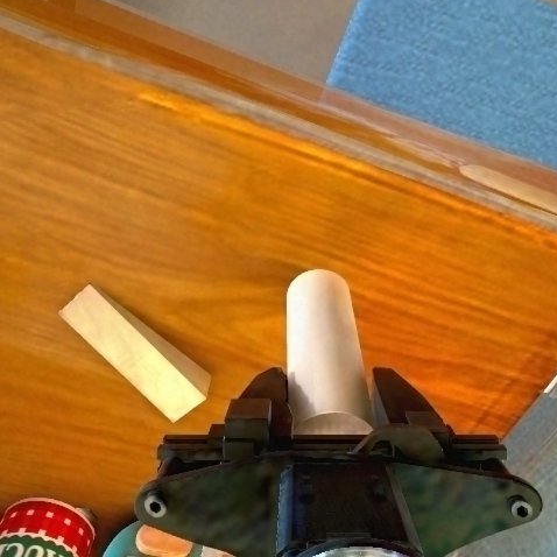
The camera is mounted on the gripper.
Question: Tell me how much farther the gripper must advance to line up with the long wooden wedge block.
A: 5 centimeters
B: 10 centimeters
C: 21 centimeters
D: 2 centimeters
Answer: B

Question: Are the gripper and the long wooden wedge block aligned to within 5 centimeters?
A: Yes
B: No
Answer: B

